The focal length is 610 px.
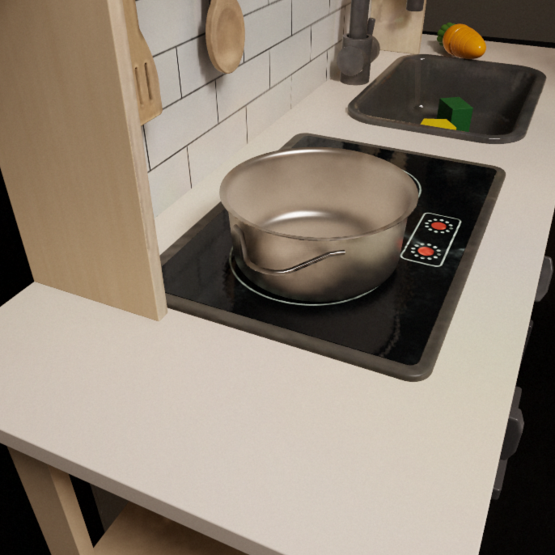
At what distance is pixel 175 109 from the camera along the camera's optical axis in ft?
1.50

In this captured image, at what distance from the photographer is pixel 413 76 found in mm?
789

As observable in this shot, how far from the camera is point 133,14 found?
35.4 centimetres

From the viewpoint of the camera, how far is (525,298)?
1.251ft

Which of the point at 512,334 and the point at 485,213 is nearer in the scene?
the point at 512,334

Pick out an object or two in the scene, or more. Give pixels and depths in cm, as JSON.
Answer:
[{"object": "silver pot", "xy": [306, 204], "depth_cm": 45.0}, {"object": "wooden spoon", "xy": [222, 27], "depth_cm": 45.1}, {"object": "orange carrot", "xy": [463, 37], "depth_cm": 75.9}]

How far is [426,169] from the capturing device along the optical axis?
520mm

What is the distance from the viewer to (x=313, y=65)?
675 mm

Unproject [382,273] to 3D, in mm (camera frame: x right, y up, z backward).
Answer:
(63, 2, -371)

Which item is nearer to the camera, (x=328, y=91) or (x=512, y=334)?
(x=512, y=334)

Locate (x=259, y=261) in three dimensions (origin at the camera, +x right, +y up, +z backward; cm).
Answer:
(-1.1, 0.9, -36.3)

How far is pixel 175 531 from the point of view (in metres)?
0.46

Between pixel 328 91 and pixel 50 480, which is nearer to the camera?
pixel 50 480

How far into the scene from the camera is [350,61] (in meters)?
0.69

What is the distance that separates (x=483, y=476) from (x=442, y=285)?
140mm

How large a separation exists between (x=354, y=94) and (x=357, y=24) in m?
0.07

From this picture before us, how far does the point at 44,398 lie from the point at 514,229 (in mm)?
336

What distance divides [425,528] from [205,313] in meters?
0.17
